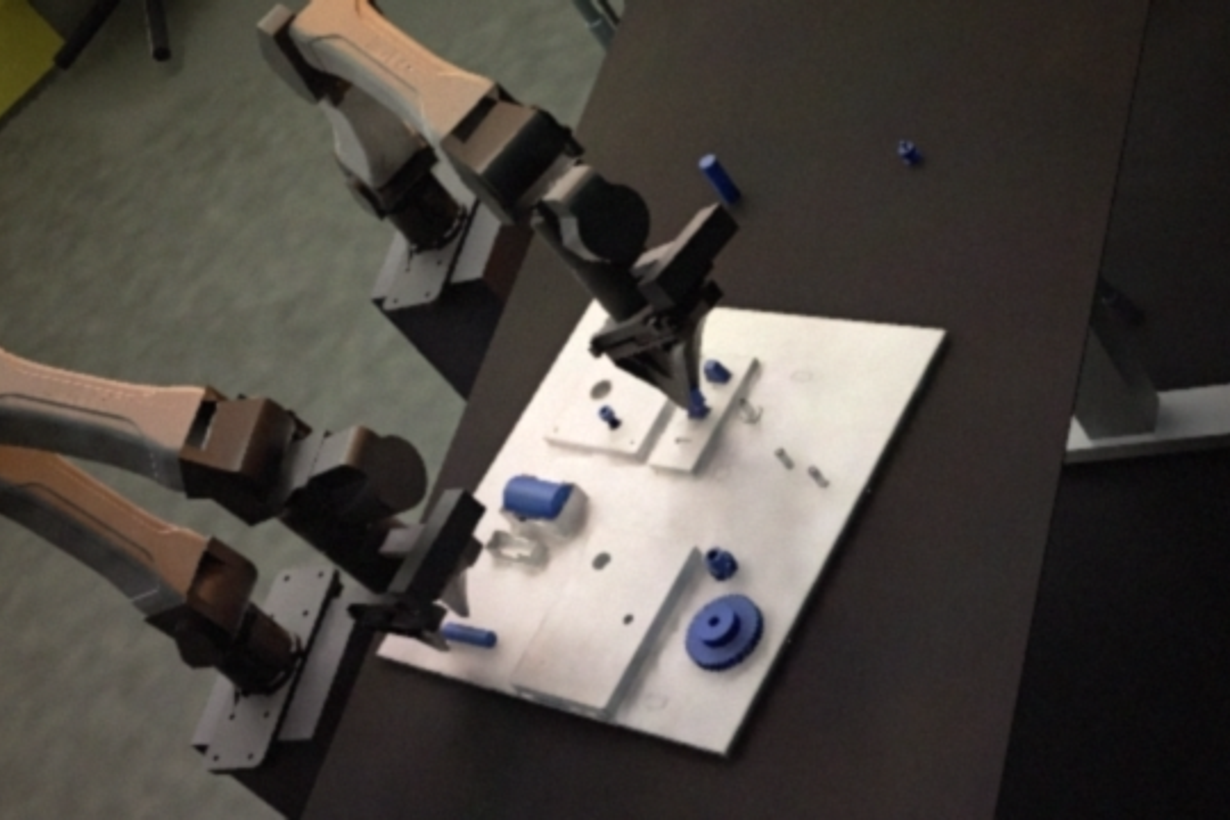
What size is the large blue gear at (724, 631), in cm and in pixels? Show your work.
Actual span ≈ 6.1 cm
Opposite edges: (690, 655), (758, 610)
Apparent span = √((758 - 690)² + (655 - 610)²) = 82 px
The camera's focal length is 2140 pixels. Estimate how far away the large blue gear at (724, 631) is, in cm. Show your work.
Distance from the camera = focal length · actual span / apparent span = 2140 · 6.1 / 82 = 159.2 cm
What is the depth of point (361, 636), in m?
1.846
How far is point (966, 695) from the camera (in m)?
1.460
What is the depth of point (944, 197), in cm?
178.0
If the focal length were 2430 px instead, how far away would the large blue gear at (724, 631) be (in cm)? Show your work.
Distance from the camera = focal length · actual span / apparent span = 2430 · 6.1 / 82 = 180.8 cm
